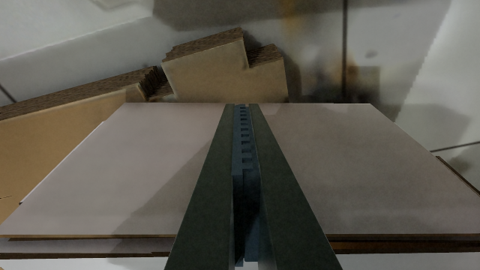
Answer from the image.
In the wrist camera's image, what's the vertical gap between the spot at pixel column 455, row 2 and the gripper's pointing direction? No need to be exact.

Up by 6 cm

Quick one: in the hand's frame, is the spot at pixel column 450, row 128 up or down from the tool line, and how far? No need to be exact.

Down by 5 cm

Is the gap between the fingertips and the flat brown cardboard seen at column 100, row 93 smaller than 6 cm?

No

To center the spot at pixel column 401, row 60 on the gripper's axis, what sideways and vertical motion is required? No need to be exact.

Right by 14 cm, up by 2 cm

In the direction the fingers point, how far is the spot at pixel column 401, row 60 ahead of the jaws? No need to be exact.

12 cm

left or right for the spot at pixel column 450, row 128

Right

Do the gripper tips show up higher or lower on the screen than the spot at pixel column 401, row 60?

Lower

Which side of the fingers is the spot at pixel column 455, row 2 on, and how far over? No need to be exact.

Right by 17 cm

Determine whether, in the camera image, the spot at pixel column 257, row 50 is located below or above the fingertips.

Above

